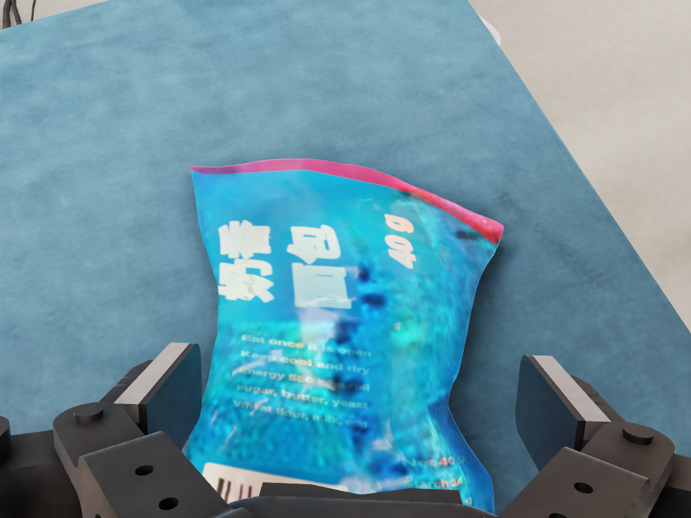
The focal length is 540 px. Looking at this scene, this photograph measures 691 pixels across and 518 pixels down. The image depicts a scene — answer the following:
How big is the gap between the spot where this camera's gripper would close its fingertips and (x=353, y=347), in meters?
0.008

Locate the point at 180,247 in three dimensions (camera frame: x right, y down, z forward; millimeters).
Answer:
(-68, -5, 223)

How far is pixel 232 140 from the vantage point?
0.242m

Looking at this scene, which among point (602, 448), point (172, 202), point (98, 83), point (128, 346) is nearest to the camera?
point (602, 448)

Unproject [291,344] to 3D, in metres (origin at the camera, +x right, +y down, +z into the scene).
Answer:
(-0.016, 0.026, 0.163)

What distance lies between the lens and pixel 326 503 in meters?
0.080

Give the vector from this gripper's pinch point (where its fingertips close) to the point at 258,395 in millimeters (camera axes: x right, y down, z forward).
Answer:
(-29, 8, 9)

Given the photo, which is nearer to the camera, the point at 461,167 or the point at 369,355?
the point at 369,355

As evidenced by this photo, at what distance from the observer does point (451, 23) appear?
0.878 feet

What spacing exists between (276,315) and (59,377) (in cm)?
9.6

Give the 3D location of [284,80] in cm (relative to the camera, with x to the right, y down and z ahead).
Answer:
(-2.9, -8.4, 25.5)

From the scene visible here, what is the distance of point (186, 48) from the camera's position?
26.2cm

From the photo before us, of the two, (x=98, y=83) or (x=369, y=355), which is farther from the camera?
(x=98, y=83)

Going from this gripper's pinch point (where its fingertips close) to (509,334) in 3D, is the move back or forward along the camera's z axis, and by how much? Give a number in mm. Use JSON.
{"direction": "forward", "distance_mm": 58}

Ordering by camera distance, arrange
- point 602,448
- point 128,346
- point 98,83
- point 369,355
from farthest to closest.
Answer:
point 98,83
point 128,346
point 369,355
point 602,448

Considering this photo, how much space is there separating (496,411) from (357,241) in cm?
8.2

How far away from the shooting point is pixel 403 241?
0.188 metres

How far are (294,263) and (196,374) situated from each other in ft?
0.169

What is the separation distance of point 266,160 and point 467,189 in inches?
3.39

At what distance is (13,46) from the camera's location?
26.3 centimetres

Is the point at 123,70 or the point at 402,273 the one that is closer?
the point at 402,273

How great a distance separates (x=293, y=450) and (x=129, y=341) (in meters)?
0.094

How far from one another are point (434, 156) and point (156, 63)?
0.140 m

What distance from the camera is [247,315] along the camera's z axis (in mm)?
177

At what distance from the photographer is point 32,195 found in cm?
23.2

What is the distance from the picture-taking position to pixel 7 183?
0.234 metres

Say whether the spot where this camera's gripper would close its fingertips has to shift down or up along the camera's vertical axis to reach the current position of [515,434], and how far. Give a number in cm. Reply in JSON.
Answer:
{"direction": "down", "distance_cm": 3.1}
